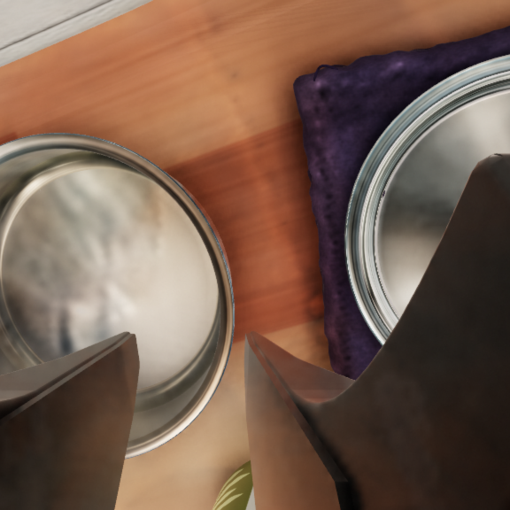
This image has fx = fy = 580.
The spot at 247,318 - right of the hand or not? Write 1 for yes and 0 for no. 1
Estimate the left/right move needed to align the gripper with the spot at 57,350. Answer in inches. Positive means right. -2.0
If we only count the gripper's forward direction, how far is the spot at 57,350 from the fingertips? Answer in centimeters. 4.2
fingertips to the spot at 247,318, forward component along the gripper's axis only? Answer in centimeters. 3.9
